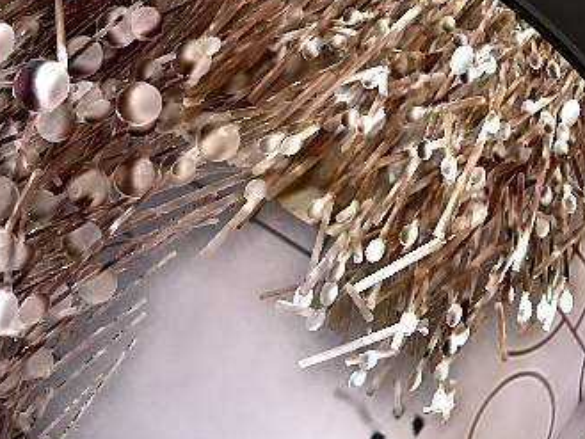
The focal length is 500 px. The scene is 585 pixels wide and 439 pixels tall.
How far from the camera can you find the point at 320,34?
129 mm

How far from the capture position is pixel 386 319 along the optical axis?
147mm

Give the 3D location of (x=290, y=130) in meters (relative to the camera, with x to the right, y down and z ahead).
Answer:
(0.000, -0.022, 0.122)

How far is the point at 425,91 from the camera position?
0.468ft

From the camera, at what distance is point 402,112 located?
0.467 feet

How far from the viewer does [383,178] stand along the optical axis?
13.9 centimetres

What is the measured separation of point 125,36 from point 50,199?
43 millimetres

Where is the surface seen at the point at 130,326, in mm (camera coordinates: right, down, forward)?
(-44, 29, 130)

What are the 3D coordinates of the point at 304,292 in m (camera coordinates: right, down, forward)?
(0.003, 0.016, 0.110)

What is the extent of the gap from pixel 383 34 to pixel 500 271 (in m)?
0.07

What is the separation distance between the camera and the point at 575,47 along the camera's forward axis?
0.01 metres

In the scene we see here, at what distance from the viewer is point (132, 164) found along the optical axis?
0.11 meters

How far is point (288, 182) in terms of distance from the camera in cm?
13.1

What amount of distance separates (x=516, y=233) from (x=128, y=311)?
111 millimetres

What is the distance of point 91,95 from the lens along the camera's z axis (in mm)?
102
